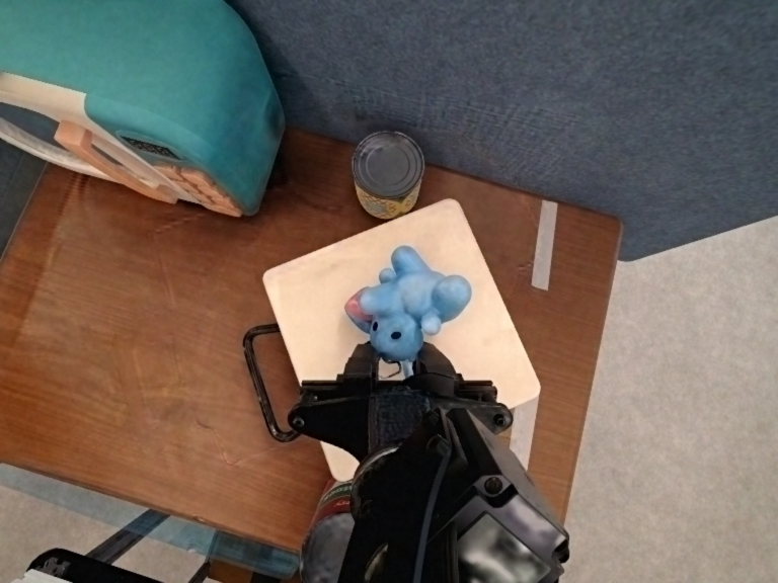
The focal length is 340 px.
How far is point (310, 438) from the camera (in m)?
0.313
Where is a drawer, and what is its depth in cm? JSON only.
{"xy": [247, 348], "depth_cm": 28.5}
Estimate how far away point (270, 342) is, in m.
0.325
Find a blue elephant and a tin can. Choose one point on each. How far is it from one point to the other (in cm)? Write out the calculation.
Blue elephant: pixel (396, 316), depth ≈ 19.0 cm
Tin can: pixel (378, 158), depth ≈ 29.8 cm
Gap across the image ≈ 13.3 cm
Depth gap = 29.8 - 19.0 = 10.8 cm
Distance = √(gap across the image² + depth gap²) = √(13.3² + 10.8²) = 17.1 cm
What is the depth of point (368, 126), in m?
0.323
